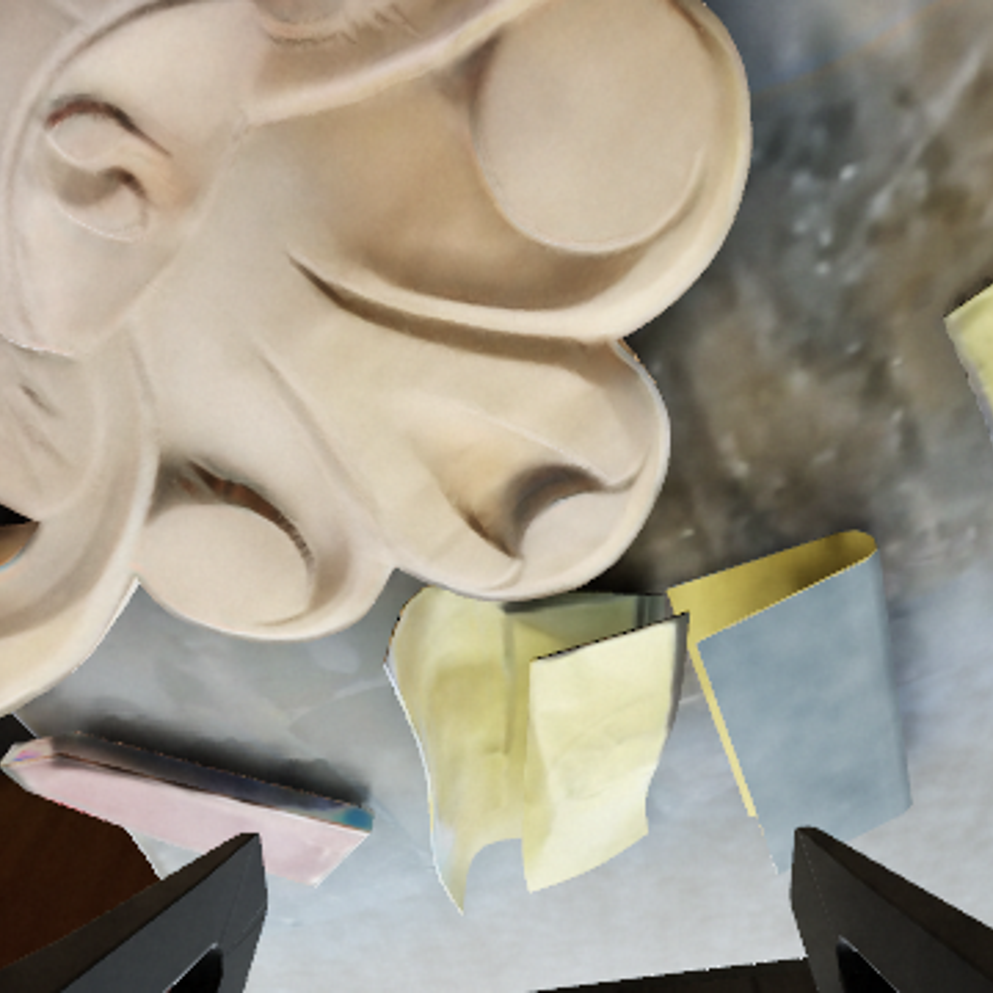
**Question:** sideways + vertical offset from gripper axis to the spot at pixel (917, 139)
**Answer:** Right by 7.1cm / up by 11.5cm

**Question:** Looking at the image, does the small pink sanding block sit to the right of the end effector? Reply YES or NO.
**Answer:** NO

**Question:** Please find the distance between the spot at pixel (362, 12) and the gripper's fingertips.
**Answer:** 12.5cm

**Question:** Please say distance from gripper finger tip until the spot at pixel (795, 144).
**Answer:** 13.1cm

**Question:** Distance of the small pink sanding block from the lens?
**Answer:** 18.8cm

**Question:** i need the depth for the spot at pixel (917, 139)
**Answer:** 11.8cm

